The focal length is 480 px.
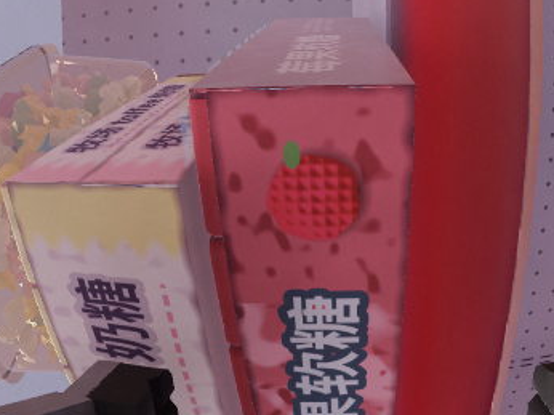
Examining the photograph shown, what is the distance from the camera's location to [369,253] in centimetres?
8.9

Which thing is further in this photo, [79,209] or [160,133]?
[160,133]

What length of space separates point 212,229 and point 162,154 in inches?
0.74

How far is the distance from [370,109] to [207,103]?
0.027 m

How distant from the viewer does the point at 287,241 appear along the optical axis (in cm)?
9.0

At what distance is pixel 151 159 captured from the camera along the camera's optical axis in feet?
0.304

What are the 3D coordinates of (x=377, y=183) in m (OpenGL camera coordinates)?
(0.017, 0.004, -0.082)

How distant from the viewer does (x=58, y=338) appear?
102mm

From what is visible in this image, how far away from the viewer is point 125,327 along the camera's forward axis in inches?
3.81

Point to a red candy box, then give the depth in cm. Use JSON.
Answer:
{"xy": [335, 239], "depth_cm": 8.8}

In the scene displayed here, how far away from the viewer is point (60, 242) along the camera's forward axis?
0.294 ft

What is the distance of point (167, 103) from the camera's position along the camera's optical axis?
142 mm

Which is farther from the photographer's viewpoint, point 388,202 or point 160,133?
point 160,133

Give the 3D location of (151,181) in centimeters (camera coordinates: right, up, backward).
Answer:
(-2.2, 0.4, -8.2)

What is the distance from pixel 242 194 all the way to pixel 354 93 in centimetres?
2.7

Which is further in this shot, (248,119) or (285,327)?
(285,327)

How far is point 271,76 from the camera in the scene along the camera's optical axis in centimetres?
8.3

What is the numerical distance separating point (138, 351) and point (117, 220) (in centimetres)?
3.3
